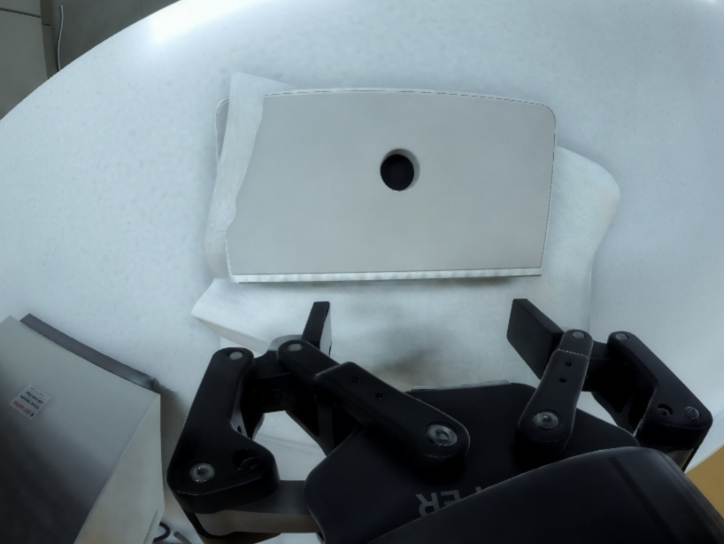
depth at the grey rectangular panel at (400, 182) ... 17.8 centimeters
the point at (625, 330) camera range ... 25.0 centimeters
closer to camera (the point at (27, 49) vs the point at (419, 323)) ... the point at (419, 323)
the point at (625, 330)–the grey rectangular panel at (400, 182) distance ... 24.5 centimeters
camera depth of the point at (242, 61) ... 16.9 centimeters
lens-to-point at (720, 345) distance ... 27.5 centimeters
